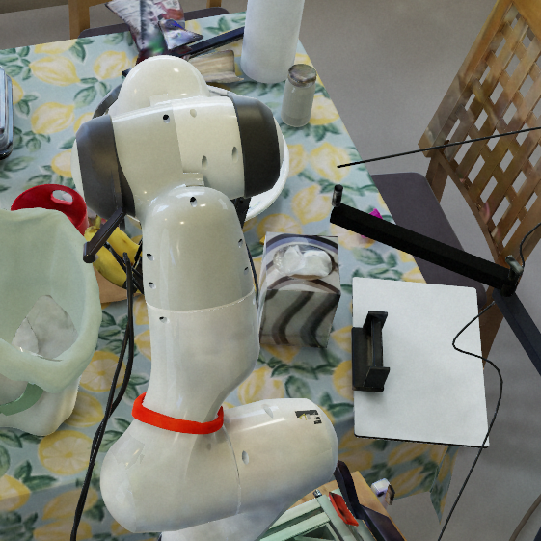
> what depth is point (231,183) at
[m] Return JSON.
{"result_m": 1.44}
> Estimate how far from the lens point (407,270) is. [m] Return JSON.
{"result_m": 2.29}
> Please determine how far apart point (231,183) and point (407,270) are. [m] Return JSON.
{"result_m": 0.89}
